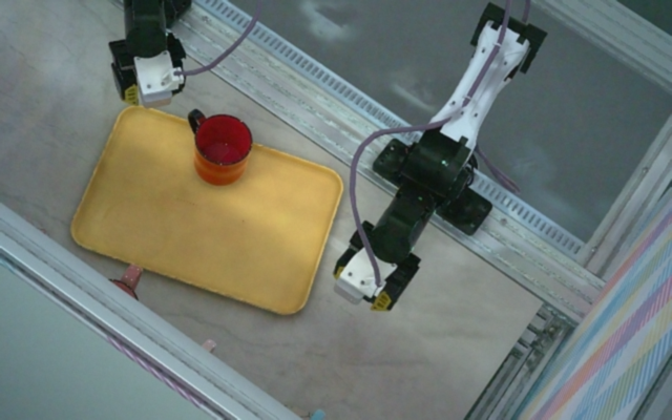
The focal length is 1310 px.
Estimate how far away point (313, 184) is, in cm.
212.0
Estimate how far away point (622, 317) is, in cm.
154.7
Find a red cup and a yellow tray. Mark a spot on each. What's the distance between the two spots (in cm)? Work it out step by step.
Red cup: at (219, 144), depth ~ 211.6 cm
Yellow tray: at (144, 151), depth ~ 209.6 cm
Gap in the image plane ~ 11.9 cm
Depth gap = 211.6 - 209.6 = 2.0 cm
Distance = sqrt(gap in the image plane**2 + depth gap**2) = sqrt(11.9**2 + 2.0**2) = 12.1 cm
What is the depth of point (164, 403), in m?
1.012
